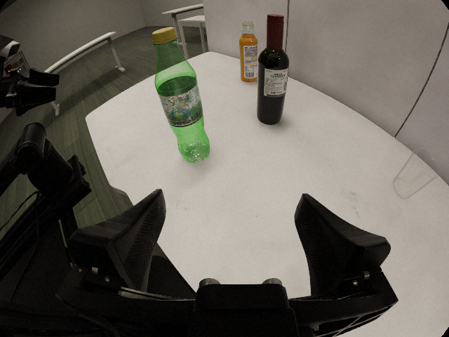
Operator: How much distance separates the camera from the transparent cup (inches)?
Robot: 8.6 inches.
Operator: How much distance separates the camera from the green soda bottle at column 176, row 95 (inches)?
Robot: 9.3 inches.
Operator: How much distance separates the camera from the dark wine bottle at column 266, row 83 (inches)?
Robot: 12.9 inches.
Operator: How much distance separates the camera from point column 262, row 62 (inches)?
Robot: 11.9 inches.
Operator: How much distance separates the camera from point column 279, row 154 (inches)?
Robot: 14.2 inches.
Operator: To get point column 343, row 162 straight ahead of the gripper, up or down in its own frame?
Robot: Down.
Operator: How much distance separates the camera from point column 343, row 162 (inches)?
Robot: 13.2 inches.
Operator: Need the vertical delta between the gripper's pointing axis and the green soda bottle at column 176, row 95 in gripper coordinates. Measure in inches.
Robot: Up 2.5 inches.
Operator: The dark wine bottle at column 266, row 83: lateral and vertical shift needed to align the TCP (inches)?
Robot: Right 2.8 inches, up 3.3 inches.
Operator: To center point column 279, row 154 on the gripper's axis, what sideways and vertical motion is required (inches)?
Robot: Right 3.9 inches, down 2.0 inches.
